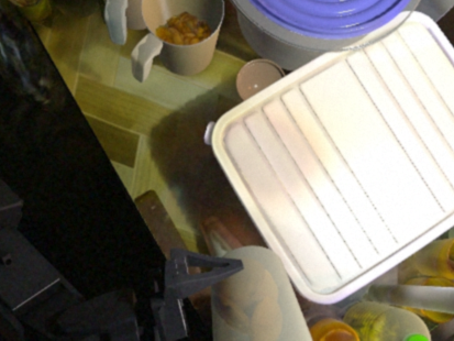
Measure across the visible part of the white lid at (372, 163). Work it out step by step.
True span ~ 29.5 cm
Endpoints: (308, 61), (424, 246)
Apparent span = sqrt((424 - 308)**2 + (246 - 61)**2) = 218 px
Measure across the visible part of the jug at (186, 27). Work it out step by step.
True span ~ 10.8 cm
Endpoints: (143, 19), (218, 34)
Apparent span = sqrt((218 - 143)**2 + (34 - 19)**2) = 76 px
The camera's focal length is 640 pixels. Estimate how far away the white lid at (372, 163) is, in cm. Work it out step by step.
Depth = focal length * true span / apparent span = 640 * 29.5 / 218 = 86.6 cm
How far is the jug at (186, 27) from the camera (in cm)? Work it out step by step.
Depth = focal length * true span / apparent span = 640 * 10.8 / 76 = 90.9 cm
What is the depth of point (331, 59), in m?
0.899
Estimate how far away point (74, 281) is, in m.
1.621
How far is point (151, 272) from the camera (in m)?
0.702
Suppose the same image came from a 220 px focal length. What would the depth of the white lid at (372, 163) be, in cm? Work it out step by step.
Depth = focal length * true span / apparent span = 220 * 29.5 / 218 = 29.8 cm
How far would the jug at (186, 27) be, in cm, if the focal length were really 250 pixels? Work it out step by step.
Depth = focal length * true span / apparent span = 250 * 10.8 / 76 = 35.5 cm
